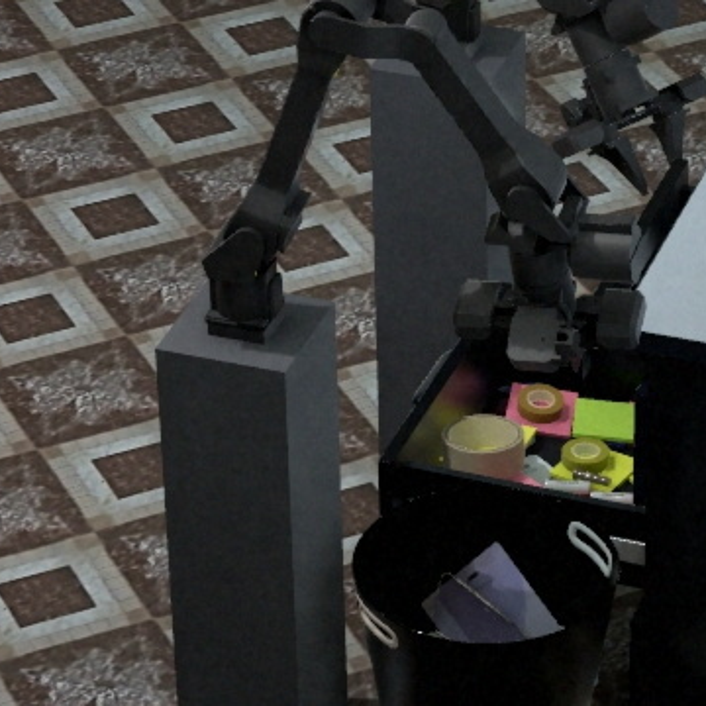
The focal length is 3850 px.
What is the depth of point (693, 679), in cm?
410.8
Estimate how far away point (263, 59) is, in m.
5.530
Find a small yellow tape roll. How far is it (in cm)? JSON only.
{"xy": [603, 457], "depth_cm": 425.9}
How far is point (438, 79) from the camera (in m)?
3.669
